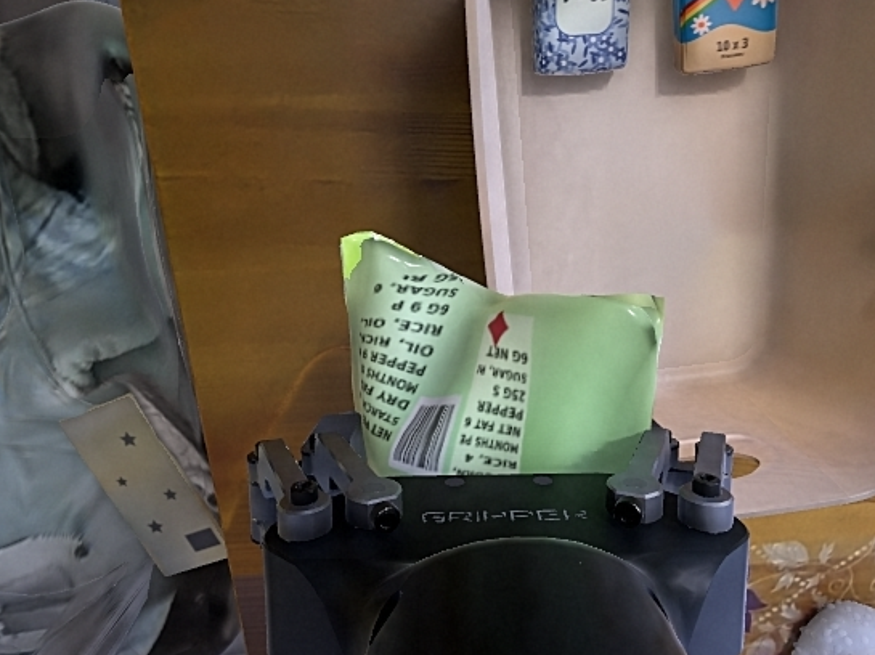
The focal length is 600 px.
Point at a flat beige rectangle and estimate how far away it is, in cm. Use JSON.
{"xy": [167, 495], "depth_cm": 45.9}
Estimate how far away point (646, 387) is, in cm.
14.4
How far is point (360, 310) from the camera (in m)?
0.193
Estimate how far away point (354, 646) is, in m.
0.096
